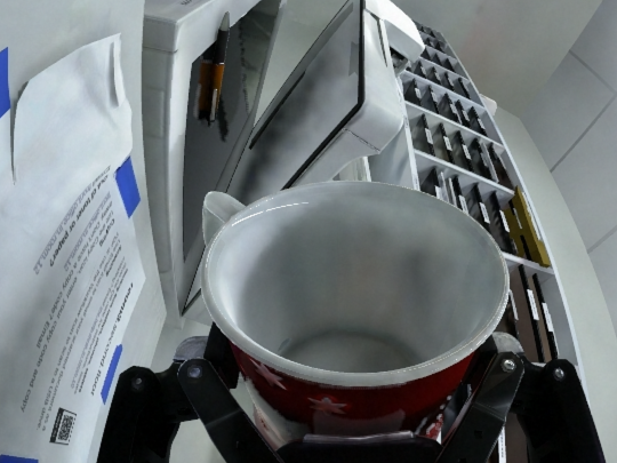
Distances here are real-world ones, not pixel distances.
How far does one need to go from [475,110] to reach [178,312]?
1.19 metres

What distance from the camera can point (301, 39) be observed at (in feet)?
5.76

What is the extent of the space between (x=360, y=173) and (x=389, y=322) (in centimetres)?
28.6

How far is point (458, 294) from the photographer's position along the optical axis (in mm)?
117

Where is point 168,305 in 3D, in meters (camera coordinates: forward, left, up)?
(0.522, 0.227, -0.120)

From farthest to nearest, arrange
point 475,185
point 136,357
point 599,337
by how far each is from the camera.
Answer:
point 599,337, point 475,185, point 136,357

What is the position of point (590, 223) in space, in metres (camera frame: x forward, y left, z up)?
(1.413, -1.494, 0.034)

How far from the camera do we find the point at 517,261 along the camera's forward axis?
64.7cm

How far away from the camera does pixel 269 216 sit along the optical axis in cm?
13.0

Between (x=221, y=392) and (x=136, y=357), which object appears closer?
(x=221, y=392)

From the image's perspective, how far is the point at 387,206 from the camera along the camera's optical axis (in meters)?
0.14

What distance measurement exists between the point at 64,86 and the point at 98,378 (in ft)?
0.80

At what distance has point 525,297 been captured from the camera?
0.61 metres

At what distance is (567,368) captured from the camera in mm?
85

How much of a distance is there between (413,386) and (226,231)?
75 mm

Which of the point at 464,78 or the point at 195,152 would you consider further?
the point at 464,78

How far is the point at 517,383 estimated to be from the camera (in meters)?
0.09

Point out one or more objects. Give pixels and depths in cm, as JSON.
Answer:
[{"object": "red mug", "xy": [366, 277], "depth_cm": 15.8}, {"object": "writing instrument", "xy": [225, 24], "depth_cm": 26.8}, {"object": "document feeder", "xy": [347, 102], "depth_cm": 26.3}]
